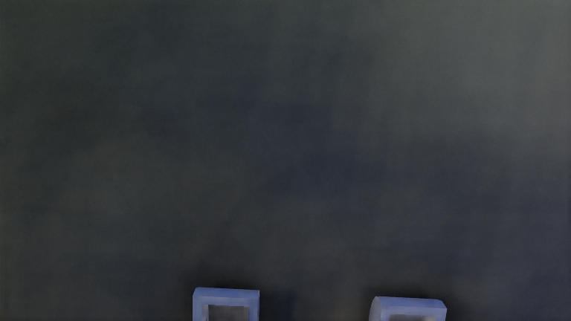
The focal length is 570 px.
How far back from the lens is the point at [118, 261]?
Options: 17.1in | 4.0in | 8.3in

4.0in

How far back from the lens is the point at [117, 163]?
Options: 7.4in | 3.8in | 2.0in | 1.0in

3.8in

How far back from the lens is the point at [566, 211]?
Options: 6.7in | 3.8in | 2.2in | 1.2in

3.8in

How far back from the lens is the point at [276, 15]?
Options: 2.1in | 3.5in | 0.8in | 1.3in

3.5in

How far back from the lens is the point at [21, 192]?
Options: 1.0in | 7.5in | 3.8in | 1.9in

3.8in

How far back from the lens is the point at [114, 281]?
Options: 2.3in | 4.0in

4.0in

